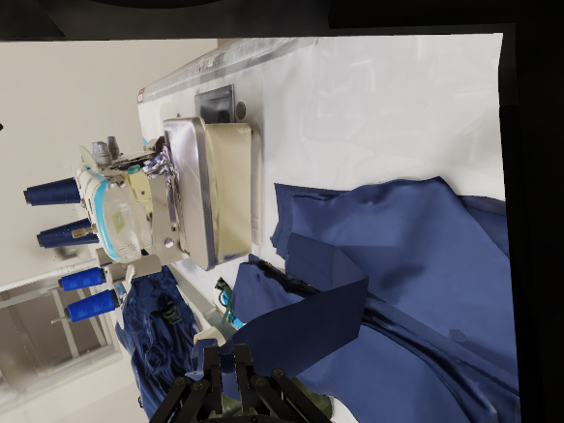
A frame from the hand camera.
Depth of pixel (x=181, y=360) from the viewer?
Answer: The depth is 68.7 cm.
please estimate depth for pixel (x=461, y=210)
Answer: Close to 26.6 cm.
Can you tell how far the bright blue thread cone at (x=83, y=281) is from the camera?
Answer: Estimated at 62.3 cm.
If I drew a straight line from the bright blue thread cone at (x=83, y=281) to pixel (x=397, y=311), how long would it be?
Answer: That's roughly 69.4 cm.
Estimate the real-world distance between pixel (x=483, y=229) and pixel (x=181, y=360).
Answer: It's about 70.7 cm.
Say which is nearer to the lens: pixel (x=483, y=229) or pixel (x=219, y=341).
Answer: Should be pixel (x=483, y=229).
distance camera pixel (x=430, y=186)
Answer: Pixel (x=430, y=186) sits about 28.0 cm away.
